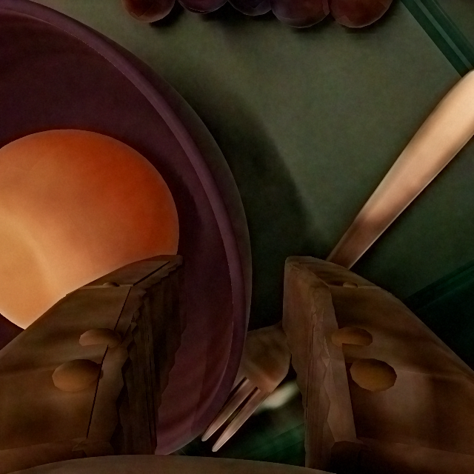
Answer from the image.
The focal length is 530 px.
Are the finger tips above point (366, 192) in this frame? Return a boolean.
false

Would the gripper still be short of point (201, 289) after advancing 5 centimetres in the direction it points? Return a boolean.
false

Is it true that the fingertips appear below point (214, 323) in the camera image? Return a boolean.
false

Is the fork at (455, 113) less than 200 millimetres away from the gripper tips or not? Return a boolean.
true

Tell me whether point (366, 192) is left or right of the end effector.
right

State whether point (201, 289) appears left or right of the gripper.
left

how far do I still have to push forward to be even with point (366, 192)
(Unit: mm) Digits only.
24

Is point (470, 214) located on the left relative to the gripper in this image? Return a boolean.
false

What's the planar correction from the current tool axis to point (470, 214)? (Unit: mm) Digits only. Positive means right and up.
74, 16

